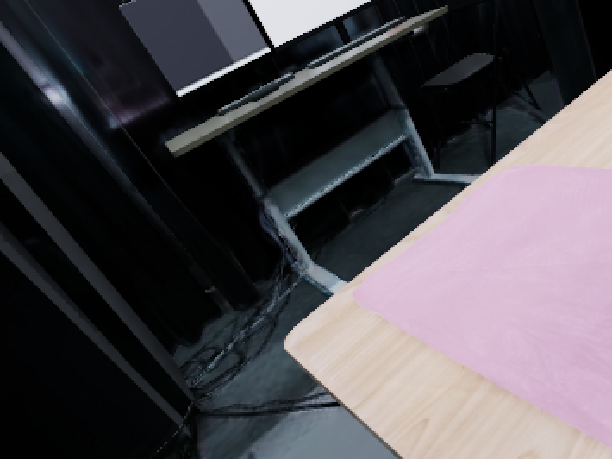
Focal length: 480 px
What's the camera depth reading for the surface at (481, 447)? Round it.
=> 22cm.
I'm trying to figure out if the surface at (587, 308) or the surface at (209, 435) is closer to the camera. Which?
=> The surface at (587, 308).
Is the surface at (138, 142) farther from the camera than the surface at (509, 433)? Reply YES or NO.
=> YES.
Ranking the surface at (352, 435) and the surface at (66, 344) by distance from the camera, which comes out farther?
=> The surface at (66, 344).
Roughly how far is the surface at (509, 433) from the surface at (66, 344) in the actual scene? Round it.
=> 128cm.
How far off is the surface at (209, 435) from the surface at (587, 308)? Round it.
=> 142cm.
